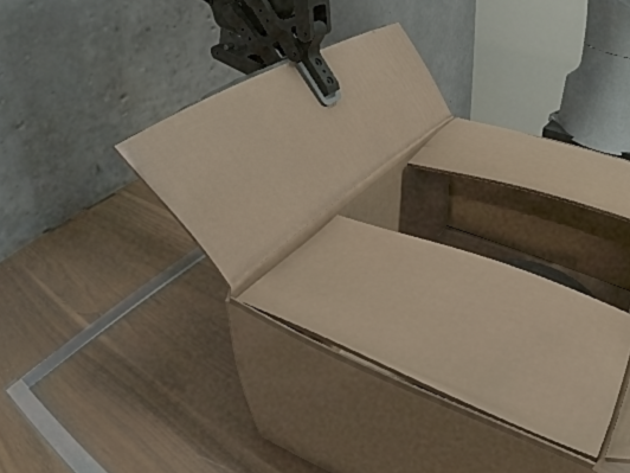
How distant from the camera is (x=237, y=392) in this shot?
39.6 centimetres

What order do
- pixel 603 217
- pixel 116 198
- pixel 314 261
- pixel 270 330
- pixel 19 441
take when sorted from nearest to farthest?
1. pixel 270 330
2. pixel 314 261
3. pixel 19 441
4. pixel 603 217
5. pixel 116 198

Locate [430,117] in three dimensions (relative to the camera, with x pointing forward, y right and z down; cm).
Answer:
(45.6, 10.0, -10.6)

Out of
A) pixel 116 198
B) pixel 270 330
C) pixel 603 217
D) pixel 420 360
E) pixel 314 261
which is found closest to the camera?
pixel 420 360

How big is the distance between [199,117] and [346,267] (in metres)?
0.12

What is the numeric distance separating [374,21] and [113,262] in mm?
723

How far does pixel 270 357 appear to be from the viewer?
28.9 cm

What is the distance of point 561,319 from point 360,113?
0.22 metres

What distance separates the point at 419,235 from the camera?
0.49m

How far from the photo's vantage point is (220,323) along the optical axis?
1.521 feet

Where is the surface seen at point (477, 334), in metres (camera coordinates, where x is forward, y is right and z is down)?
(0.249, 0.080, 0.048)

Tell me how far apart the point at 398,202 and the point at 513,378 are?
8.98 inches

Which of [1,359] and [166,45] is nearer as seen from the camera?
[1,359]

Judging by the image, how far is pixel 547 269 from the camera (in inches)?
15.74

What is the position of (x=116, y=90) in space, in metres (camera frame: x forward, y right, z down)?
(0.652, -0.261, -0.194)

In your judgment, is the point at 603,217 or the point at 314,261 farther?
the point at 603,217

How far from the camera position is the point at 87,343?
0.46m

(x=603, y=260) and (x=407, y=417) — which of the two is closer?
(x=407, y=417)

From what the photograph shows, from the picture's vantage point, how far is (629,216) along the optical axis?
32.5cm

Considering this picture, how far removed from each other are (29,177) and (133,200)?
14.2 cm

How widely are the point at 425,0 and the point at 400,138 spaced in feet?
2.79

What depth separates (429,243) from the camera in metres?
0.32

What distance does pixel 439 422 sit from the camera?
0.756 ft
